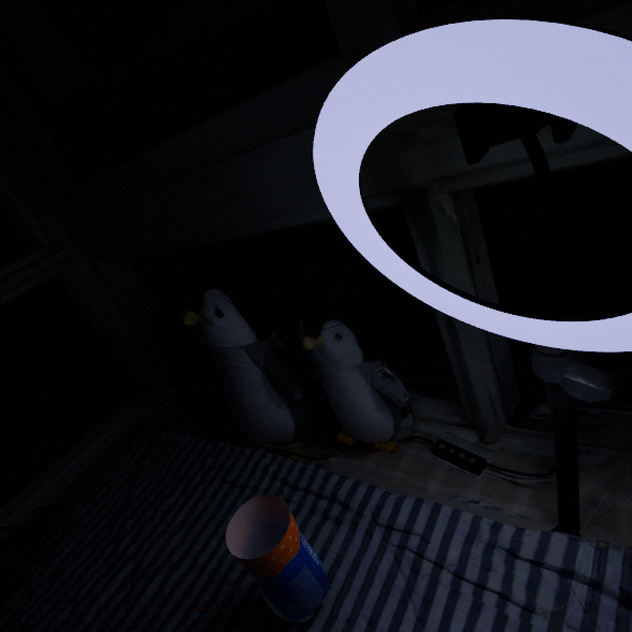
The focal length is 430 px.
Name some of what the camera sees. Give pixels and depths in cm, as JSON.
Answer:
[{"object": "ring light", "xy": [537, 77], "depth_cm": 16.5}, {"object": "small white penguin plush", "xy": [354, 383], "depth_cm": 55.1}, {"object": "large white penguin plush", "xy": [264, 387], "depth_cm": 63.4}]

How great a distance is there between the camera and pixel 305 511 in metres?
0.54

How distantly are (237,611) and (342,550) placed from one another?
131 mm

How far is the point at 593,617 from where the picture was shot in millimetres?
340

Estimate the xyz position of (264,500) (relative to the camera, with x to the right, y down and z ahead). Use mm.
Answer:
(-51, 184, 427)

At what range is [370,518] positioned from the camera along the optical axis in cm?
49.7

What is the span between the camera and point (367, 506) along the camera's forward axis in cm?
51.1

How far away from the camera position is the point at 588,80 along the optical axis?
15.7cm

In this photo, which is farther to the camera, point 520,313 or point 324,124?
point 520,313

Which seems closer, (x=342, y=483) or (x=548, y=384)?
(x=548, y=384)

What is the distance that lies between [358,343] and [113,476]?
54.6 centimetres

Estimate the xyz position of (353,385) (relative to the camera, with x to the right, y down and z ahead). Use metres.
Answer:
(0.048, 0.090, 0.553)

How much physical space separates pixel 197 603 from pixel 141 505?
227 mm

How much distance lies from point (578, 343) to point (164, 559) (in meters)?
0.56

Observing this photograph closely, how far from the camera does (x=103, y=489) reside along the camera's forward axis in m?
0.75

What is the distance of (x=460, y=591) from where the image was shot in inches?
15.65

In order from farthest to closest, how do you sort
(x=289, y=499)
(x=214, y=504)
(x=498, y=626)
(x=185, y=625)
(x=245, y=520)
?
1. (x=214, y=504)
2. (x=289, y=499)
3. (x=185, y=625)
4. (x=245, y=520)
5. (x=498, y=626)

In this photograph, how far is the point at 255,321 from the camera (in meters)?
0.59
